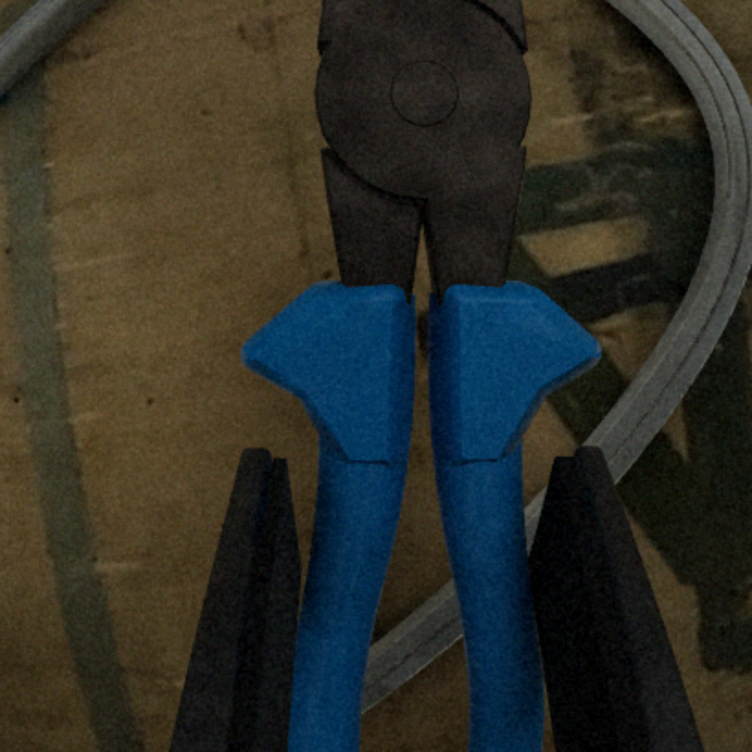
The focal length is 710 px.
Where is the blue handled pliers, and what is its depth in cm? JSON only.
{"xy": [430, 132], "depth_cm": 9.5}
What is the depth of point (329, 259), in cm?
18.4
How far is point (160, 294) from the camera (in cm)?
18.8
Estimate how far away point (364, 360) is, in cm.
9.7
